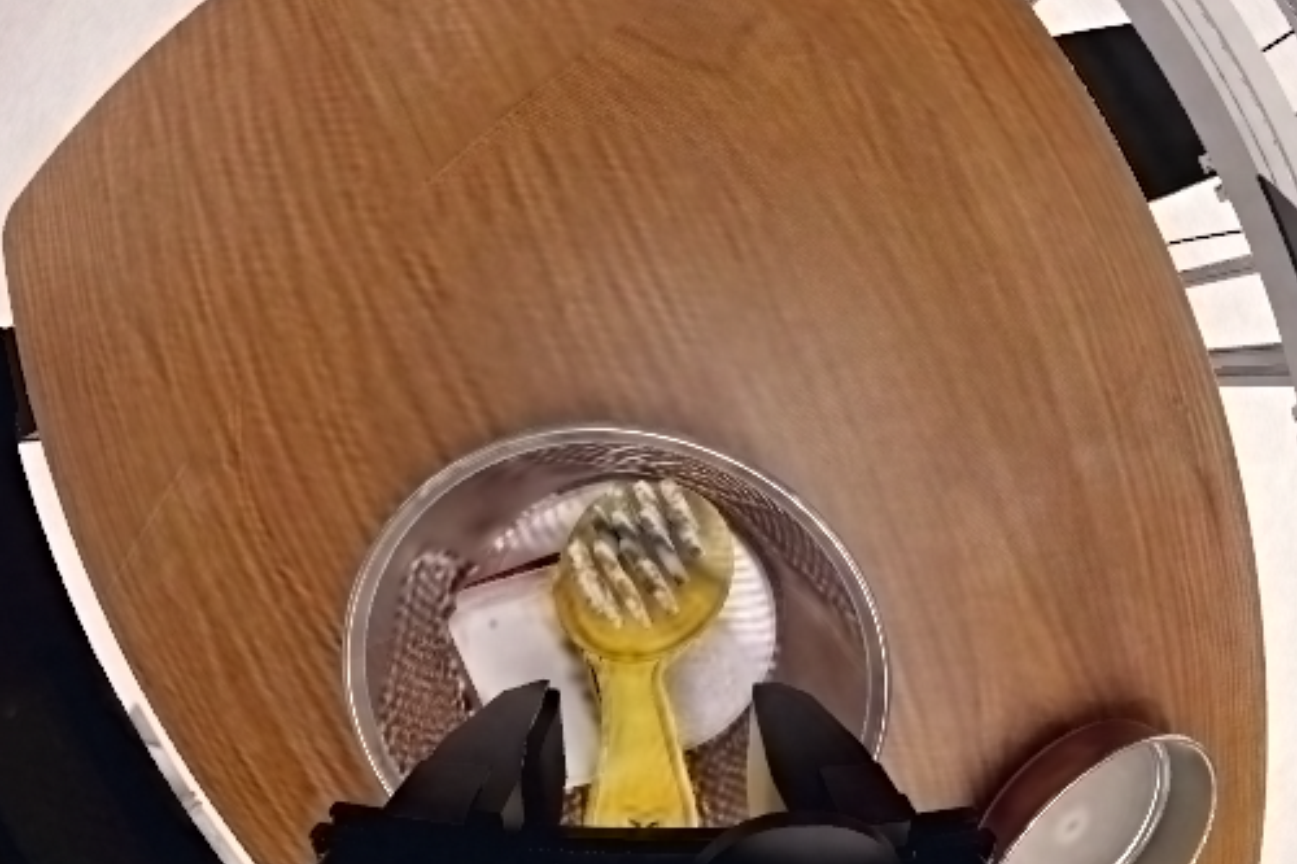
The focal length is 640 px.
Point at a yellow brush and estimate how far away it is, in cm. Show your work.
Position in the image: (665, 585)
Edge pixels: (643, 482), (643, 824)
Apparent size = 824 - 482 = 342 px
True size: about 8.4 cm
Distance = focal length * true size / apparent size = 640 * 8.4 / 342 = 15.7 cm
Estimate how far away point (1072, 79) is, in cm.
14.5
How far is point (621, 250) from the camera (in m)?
0.16
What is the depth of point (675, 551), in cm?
15.3
